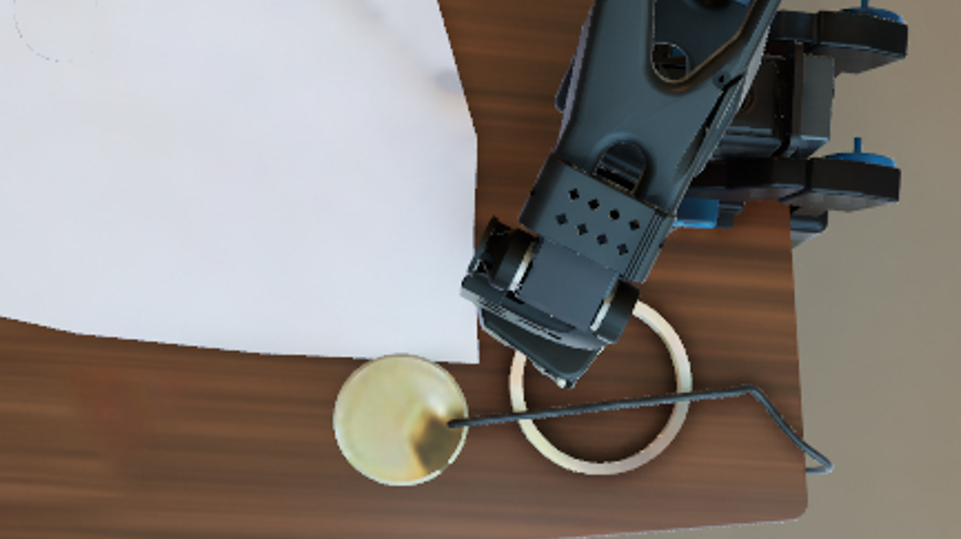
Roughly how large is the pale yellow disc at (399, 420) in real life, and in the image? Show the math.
True size ≈ 6.5 cm
Endpoints: (355, 465), (448, 372)
Apparent size = √((448 - 355)² + (465 - 372)²) = 132 px
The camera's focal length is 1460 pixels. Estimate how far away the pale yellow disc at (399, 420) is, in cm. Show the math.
Depth = focal length · true size / apparent size = 1460 · 6.5 / 132 = 71.9 cm
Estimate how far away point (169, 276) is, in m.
0.709
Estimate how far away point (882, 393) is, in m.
1.547
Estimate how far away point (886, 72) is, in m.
1.551
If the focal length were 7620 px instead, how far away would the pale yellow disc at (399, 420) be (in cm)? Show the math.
Depth = focal length · true size / apparent size = 7620 · 6.5 / 132 = 375.2 cm
